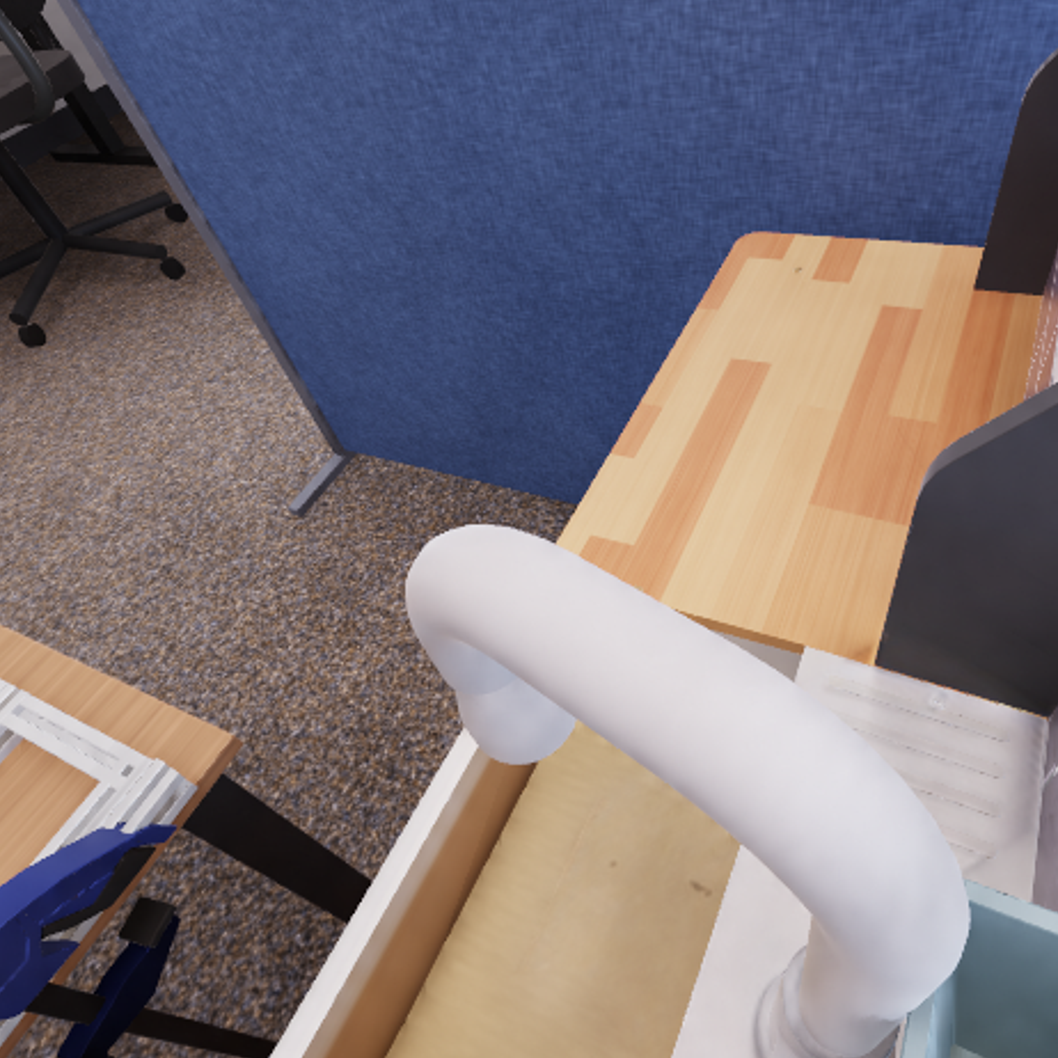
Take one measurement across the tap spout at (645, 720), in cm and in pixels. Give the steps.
Real span ~ 11.6 cm
Edge pixels: (435, 537), (943, 980)
Span in pixels = sqrt((943 - 435)**2 + (980 - 537)**2) = 674 px
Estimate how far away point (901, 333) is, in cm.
54.1
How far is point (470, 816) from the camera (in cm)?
41.1
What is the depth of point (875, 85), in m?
0.568
